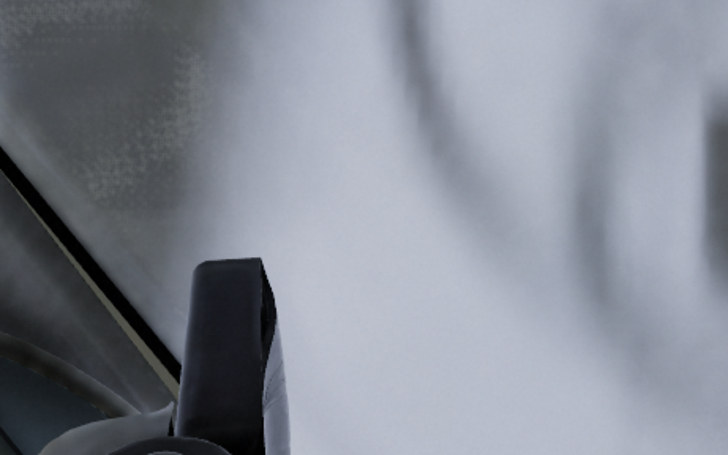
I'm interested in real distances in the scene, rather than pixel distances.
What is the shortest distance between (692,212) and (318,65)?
0.270ft

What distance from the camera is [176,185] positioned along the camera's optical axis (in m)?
0.328

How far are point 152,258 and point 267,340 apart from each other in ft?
0.648

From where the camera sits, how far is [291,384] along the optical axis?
349mm

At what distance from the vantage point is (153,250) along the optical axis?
33.4 cm

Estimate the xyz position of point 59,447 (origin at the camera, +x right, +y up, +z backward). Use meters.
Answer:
(-0.024, -0.018, -0.130)

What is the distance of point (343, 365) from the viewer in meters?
0.347

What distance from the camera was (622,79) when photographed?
1.066ft

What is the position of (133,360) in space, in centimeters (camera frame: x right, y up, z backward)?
(-5.0, -2.9, -35.6)

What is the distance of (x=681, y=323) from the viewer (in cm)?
34.8

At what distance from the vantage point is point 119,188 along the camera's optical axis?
32.8cm

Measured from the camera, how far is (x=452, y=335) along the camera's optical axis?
345 mm

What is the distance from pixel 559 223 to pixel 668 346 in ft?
0.124

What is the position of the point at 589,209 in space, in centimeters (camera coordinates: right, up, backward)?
(4.5, 0.4, -33.6)

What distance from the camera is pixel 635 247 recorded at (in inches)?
13.38
